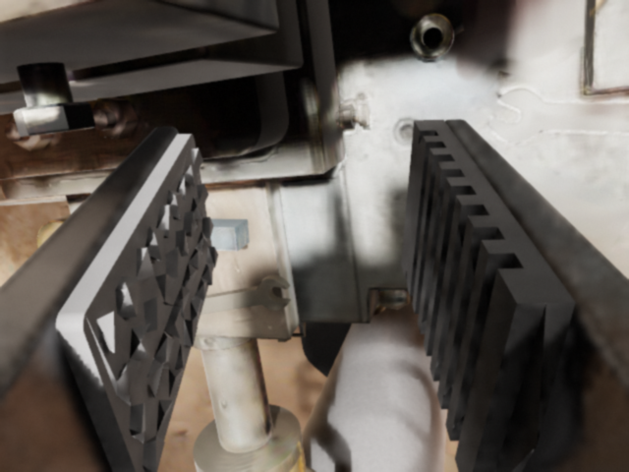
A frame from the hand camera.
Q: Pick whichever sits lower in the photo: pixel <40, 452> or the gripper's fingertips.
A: pixel <40, 452>
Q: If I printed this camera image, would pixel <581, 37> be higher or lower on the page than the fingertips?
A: higher
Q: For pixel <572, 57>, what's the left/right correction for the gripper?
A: right by 0.114 metres
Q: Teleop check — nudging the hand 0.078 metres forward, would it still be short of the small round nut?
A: yes
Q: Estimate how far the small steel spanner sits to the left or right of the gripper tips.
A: left by 0.054 metres
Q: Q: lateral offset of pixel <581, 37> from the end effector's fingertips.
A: right by 0.116 metres
